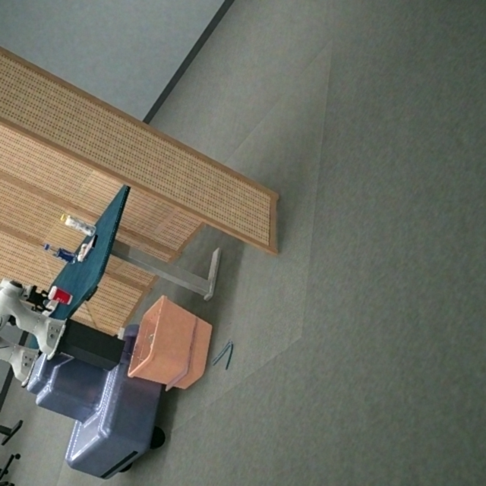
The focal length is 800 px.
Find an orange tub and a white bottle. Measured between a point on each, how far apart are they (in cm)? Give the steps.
Orange tub: at (180, 365), depth ≈ 421.7 cm
White bottle: at (89, 231), depth ≈ 480.8 cm
Gap across the image ≈ 92.9 cm
Depth gap = 480.8 - 421.7 = 59.1 cm
Distance = √(gap across the image² + depth gap²) = √(92.9² + 59.1²) = 110.1 cm
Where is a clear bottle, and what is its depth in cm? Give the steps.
Location: (73, 257)
Edges: (48, 247), (75, 260)
Apparent span = √((75 - 48)² + (260 - 247)²) = 30 px
True span ≈ 18.3 cm
Distance = focal length × true span / apparent span = 800 × 18.3 / 30 = 488.0 cm
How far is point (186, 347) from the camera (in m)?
4.29
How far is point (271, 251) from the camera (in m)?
4.04
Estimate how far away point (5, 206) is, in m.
5.47
